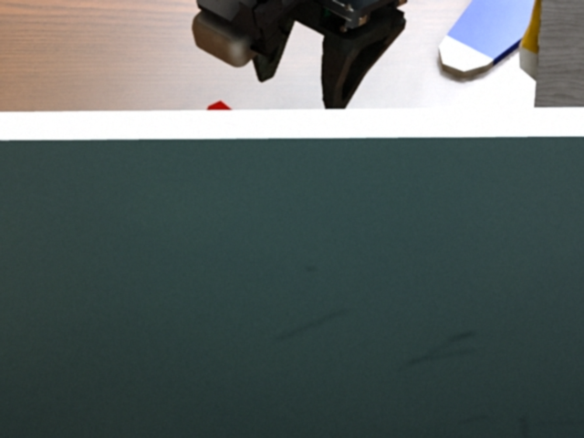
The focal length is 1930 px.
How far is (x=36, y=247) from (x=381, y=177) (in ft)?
0.579

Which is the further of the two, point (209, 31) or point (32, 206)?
point (209, 31)

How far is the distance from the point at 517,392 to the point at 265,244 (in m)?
0.175

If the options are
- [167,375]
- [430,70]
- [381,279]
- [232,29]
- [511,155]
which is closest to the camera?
[511,155]

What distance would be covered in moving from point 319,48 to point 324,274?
55.7 cm

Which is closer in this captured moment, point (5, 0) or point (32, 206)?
point (32, 206)

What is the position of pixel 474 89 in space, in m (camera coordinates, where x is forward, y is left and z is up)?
(1.450, -0.137, 0.097)

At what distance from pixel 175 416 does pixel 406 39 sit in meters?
0.531

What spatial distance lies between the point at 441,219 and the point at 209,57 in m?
0.594

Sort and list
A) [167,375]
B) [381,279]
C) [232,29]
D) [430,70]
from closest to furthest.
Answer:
[381,279] < [167,375] < [232,29] < [430,70]

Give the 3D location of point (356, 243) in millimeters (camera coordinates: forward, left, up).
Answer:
(935, -31, -12)

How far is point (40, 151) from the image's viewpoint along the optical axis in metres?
0.895

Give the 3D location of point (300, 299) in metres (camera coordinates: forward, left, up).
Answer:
(0.968, -0.004, -0.041)

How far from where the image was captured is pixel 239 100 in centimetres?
145.3

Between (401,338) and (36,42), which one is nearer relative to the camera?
(401,338)

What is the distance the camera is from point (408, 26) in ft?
4.924

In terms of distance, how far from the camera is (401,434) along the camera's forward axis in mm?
1051

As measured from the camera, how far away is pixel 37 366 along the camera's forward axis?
3.332 ft

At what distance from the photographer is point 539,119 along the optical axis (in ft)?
2.899

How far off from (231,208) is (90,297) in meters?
0.100

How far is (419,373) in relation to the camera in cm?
101.0

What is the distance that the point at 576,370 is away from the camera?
1004mm

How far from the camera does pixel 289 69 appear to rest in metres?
1.473
